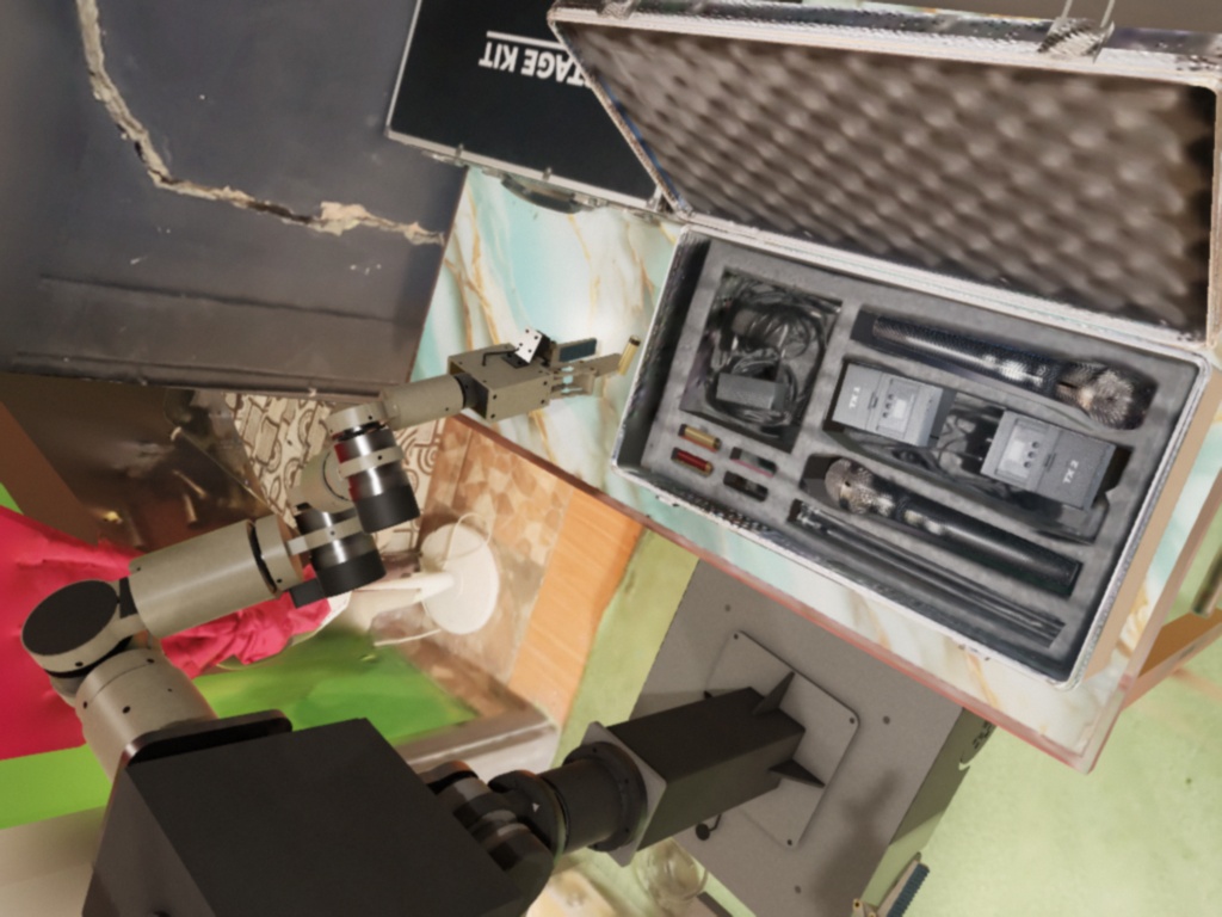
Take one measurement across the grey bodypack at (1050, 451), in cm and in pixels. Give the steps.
True size ≈ 5.9 cm
Edge pixels: (1035, 493), (1059, 427)
Apparent size = sqrt((1059 - 1035)^2 + (493 - 427)^2) = 70 px
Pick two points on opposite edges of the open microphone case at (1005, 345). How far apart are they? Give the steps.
True size ≈ 52.8 cm
Edge pixels: (644, 345), (1216, 345)
Apparent size = 1216 - 644 = 572 px
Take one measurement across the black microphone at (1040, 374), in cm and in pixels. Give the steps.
True size ≈ 24.9 cm
Edge pixels: (875, 319), (1146, 410)
Apparent size = sqrt((1146 - 875)^2 + (410 - 319)^2) = 286 px
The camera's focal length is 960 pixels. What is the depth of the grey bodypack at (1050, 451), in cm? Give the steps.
Depth = focal length * true size / apparent size = 960 * 5.9 / 70 = 80.9 cm
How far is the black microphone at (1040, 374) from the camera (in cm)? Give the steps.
Depth = focal length * true size / apparent size = 960 * 24.9 / 286 = 83.6 cm
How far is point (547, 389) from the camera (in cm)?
102.8
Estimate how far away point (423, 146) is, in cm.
122.4
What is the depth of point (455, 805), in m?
1.059
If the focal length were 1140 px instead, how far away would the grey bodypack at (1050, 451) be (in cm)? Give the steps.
Depth = focal length * true size / apparent size = 1140 * 5.9 / 70 = 96.1 cm
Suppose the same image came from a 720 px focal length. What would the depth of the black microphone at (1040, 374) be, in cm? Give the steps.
Depth = focal length * true size / apparent size = 720 * 24.9 / 286 = 62.7 cm
